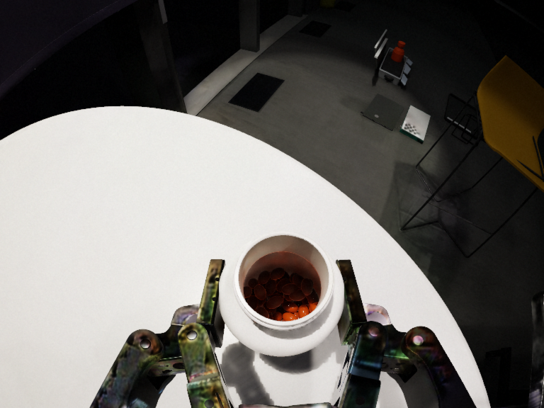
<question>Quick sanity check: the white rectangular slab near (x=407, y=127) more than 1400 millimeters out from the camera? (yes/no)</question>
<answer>yes</answer>
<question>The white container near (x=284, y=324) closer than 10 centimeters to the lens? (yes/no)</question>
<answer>yes</answer>
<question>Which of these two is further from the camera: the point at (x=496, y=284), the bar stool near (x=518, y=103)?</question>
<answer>Farther: the point at (x=496, y=284)</answer>
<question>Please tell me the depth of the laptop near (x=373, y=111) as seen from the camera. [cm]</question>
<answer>The camera is 185 centimeters from the laptop near (x=373, y=111).</answer>
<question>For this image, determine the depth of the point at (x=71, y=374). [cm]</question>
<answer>Close to 14 centimeters.</answer>
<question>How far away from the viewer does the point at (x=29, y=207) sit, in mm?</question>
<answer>I'd say 217 millimeters.</answer>
